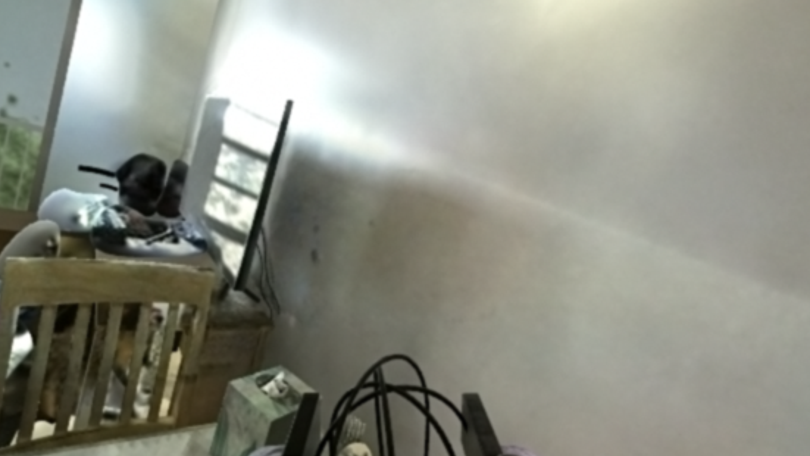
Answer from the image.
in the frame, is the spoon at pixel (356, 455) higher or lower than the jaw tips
Lower

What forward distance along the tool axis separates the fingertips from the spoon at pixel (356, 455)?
Around 32.0cm

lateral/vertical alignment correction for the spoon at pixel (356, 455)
3.9cm left, 27.9cm down

